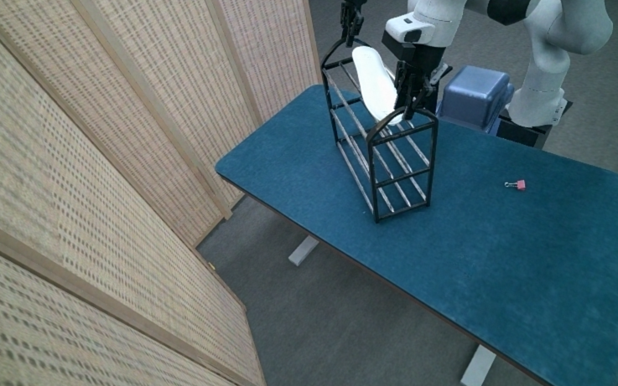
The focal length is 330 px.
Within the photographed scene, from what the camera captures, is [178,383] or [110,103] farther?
[110,103]

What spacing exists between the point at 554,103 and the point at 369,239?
0.801 metres

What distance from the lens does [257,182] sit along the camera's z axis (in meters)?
1.296

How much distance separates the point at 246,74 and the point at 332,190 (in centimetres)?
106.3

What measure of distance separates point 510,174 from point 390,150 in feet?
1.344

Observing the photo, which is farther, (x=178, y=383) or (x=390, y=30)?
(x=390, y=30)

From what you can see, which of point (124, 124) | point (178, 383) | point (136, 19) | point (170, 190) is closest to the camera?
point (178, 383)

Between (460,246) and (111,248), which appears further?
(460,246)

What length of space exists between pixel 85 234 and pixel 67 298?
19.9cm

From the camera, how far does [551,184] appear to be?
1.035 m

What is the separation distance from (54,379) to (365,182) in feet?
3.306

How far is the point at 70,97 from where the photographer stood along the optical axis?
1.255 metres

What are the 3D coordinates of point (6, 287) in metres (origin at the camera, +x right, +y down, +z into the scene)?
(-0.332, 0.104, 0.366)

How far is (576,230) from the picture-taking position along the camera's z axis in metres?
0.924

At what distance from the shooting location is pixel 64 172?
0.679 metres

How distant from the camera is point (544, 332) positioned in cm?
77.8

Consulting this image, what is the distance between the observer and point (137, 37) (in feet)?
4.522

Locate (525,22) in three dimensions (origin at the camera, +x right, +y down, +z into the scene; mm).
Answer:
(692, -546, 1056)

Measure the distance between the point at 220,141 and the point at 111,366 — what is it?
5.294 feet

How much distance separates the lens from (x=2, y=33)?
674 millimetres

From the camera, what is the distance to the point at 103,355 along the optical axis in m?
0.429

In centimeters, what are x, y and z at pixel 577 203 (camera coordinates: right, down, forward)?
(79.9, 3.0, 97.8)

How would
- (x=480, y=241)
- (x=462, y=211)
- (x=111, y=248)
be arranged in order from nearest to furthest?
(x=111, y=248)
(x=480, y=241)
(x=462, y=211)
